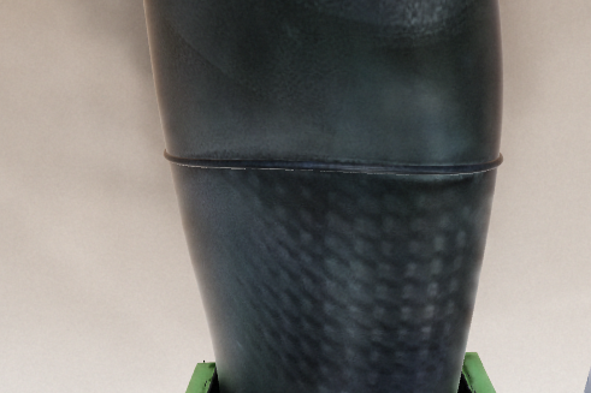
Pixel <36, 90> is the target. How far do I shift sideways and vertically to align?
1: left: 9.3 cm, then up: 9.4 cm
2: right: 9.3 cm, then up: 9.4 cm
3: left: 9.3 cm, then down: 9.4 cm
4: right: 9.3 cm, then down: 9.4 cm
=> 1
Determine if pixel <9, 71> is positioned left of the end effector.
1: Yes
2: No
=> 1
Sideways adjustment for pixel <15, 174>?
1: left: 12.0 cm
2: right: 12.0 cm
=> 1
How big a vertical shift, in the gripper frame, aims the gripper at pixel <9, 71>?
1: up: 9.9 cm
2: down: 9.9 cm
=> 1
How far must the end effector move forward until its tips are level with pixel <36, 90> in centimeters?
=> 1.1 cm.
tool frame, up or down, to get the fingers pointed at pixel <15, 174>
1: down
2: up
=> 2
